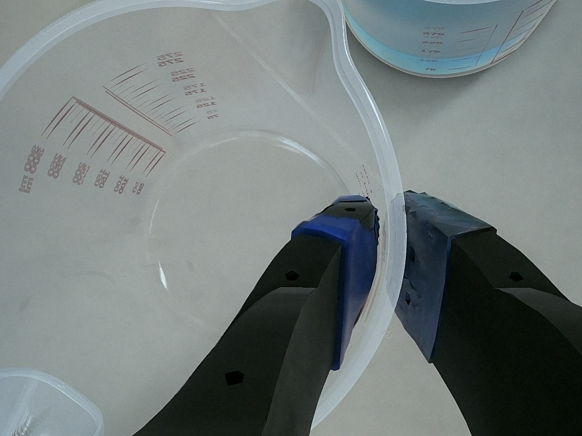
<question>How far is the point at [492, 358] from me, looking through this camera, in mm?</question>
<answer>Depth: 83 mm.</answer>
<question>What is the distance between the camera and the point at [484, 321], in mm?</question>
<answer>The point at [484, 321] sits about 84 mm away.</answer>
<question>How far away does the point at [373, 255] sit from the point where this was shot, in mm?</question>
<answer>Maybe 105 mm.</answer>
<question>Check: the point at [487, 364] nearer than 35 mm to camera? Write 1 for yes and 0 for no.</question>
<answer>0</answer>
<question>how far away is the point at [538, 131] from the point at [490, 268]
(in mm)</question>
<answer>I get 145 mm.</answer>
<question>is the camera less than 100 mm away from the point at [538, 131]
Write 1 for yes and 0 for no.</question>
<answer>0</answer>
<question>Has the point at [318, 353] got more than 200 mm of space between it and the camera? Write 1 for yes and 0 for no.</question>
<answer>0</answer>
<question>What is the direct line distance between the point at [492, 358] and the point at [484, 321], in mm?</question>
<answer>Close to 6 mm.</answer>
